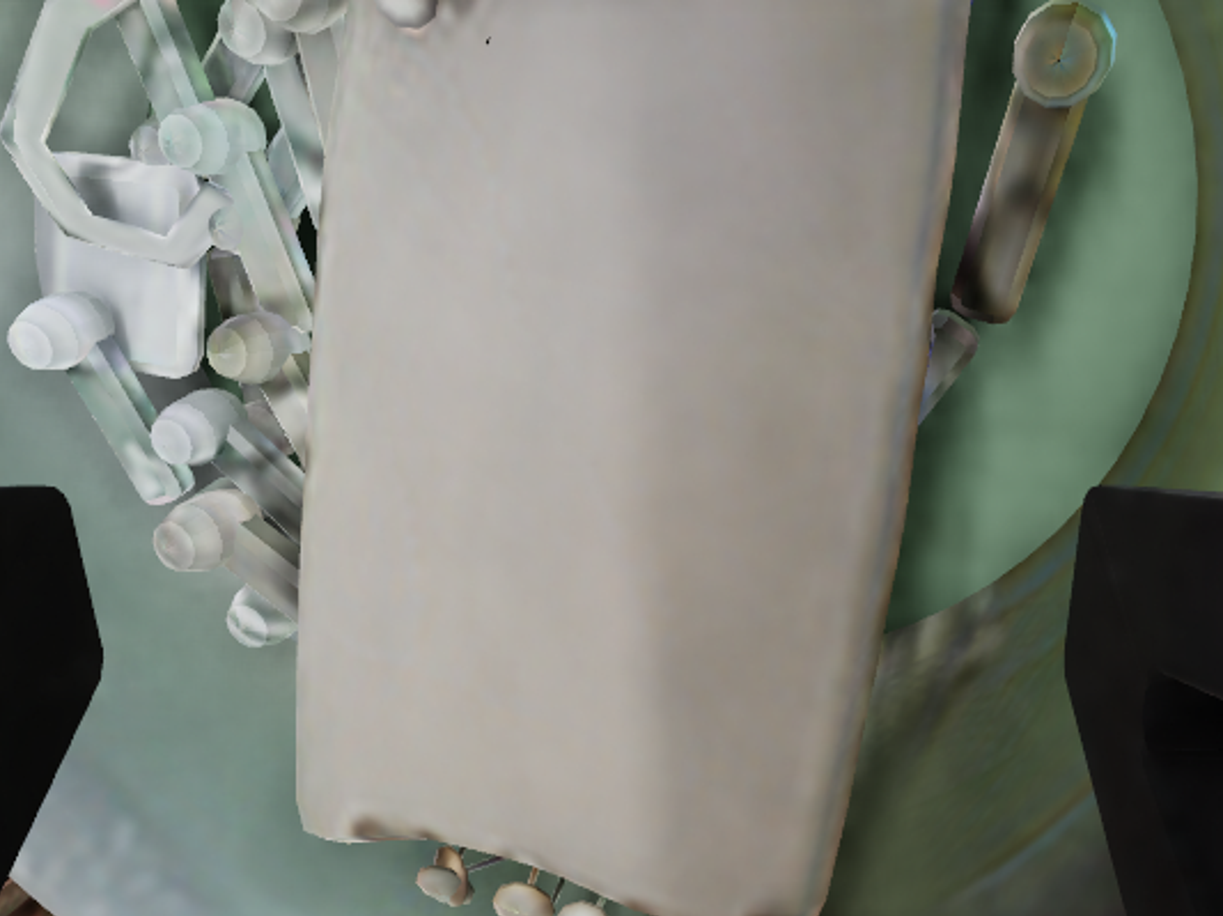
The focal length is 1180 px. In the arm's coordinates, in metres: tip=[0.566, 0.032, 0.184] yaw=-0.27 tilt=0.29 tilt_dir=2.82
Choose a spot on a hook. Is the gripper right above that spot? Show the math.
Hook: at (65, 49)
Going straight down, the gripper lands at: (839, 289)
Gap right in the image ≈ -0.153 m
Gap up in the image ≈ 0.029 m
Image right, in the arm's axes = (cos(yaw), sin(yaw)) = (cos(-0.27), sin(-0.27)) = (0.964, -0.267)
Image up, in the arm's axes = (-sin(yaw), cos(yaw)) = (0.267, 0.964)
Move = gap right × image right + gap up × image up = -0.153 × (0.964, -0.267) + 0.029 × (0.267, 0.964) = (-0.140, 0.069) m
Goal = tip + move = (0.566, 0.032) + (-0.140, 0.069) = (0.426, 0.101) m
Distance to move = √((-0.140)² + 0.069²) = 0.156 m
Lined up (within 0.02 m)? 0.156 ≥ 0.02, so no
